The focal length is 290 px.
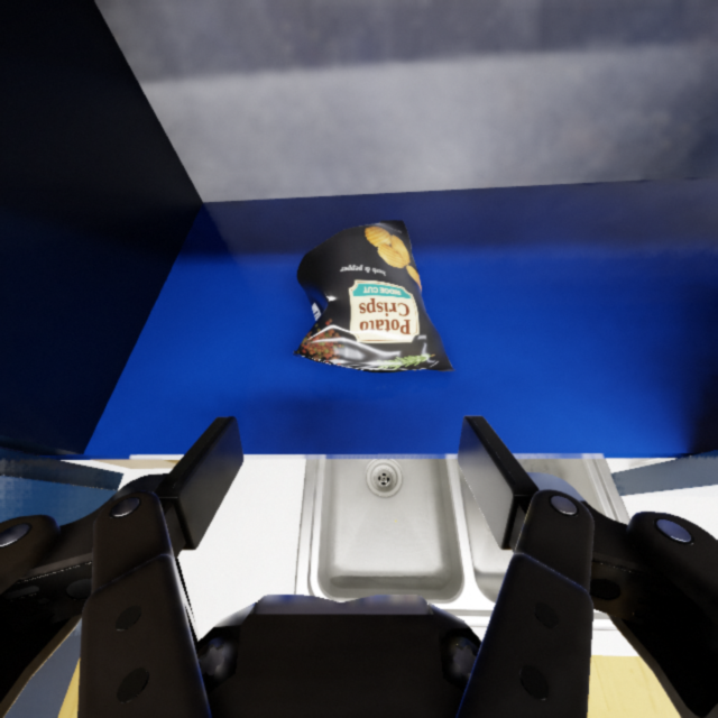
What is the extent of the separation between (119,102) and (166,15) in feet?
0.270

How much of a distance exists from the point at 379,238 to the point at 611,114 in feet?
0.975

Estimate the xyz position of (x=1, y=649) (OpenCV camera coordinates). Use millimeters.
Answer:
(-74, 60, 59)

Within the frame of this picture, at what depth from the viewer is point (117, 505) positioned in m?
0.064

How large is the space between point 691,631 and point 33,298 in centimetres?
32.9

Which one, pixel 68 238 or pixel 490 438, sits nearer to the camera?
pixel 490 438

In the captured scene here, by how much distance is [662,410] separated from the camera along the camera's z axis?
0.213 metres

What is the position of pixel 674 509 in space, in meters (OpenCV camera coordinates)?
(0.797, 0.381, 0.720)

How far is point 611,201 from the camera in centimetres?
33.8

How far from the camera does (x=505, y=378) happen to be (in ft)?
0.762

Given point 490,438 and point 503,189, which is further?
point 503,189

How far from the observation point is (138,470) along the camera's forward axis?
84.1 cm

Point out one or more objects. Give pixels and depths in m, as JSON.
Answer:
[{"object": "black packet", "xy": [385, 302], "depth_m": 0.217}]

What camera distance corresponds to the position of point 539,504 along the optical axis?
65 millimetres

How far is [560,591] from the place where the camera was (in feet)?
0.147

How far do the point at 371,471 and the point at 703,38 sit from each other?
3.219 feet

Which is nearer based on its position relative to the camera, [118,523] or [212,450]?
[118,523]

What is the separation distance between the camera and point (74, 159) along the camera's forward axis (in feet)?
0.716
